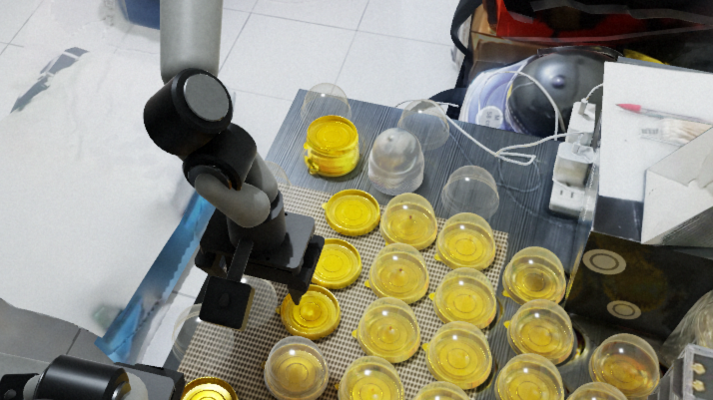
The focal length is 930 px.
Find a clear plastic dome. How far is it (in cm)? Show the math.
Pixel: (303, 373)
Edges: (265, 385), (323, 357)
Apparent span = sqrt((323 - 265)^2 + (385 - 357)^2) = 64 px
True span: about 7.0 cm
Depth = focal length * true span / apparent span = 930 * 7.0 / 64 = 101.7 cm
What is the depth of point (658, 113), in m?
1.030
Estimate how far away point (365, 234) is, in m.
1.136
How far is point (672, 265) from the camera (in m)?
0.921
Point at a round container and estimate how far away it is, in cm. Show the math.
Pixel: (466, 286)
Edges: (435, 292), (496, 301)
Apparent span = sqrt((496 - 435)^2 + (301 - 292)^2) = 62 px
True span: about 6.6 cm
Depth = focal length * true span / apparent span = 930 * 6.6 / 62 = 99.0 cm
